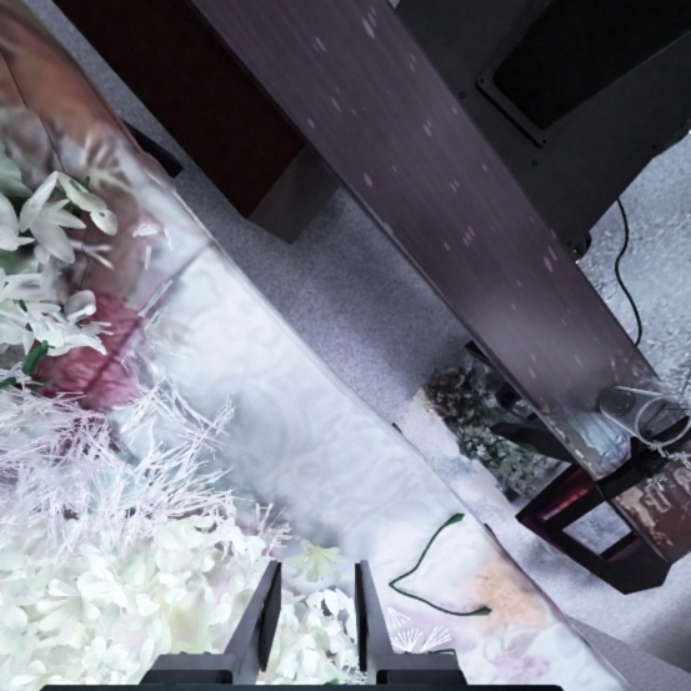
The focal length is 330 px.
A straight line from the bench at pixel x=385, y=110 to the spot at x=431, y=43 would be 0.36 m long.
The camera's distance to the bench at pixel x=385, y=110 comes out to 0.40 m.
The camera's distance to the spot at x=672, y=284 comes out to 0.99 m.
The spot at x=131, y=31 appears at a camera distance of 0.41 m.
The vector from the spot at x=343, y=654 to the spot at x=372, y=171 has a length of 0.46 m.
Comparing the spot at x=372, y=171 and the spot at x=130, y=666, the smaller distance from the camera belongs to the spot at x=130, y=666.
Measured point to point, the spot at x=672, y=284 and the spot at x=131, y=31 are 1.35 m apart.
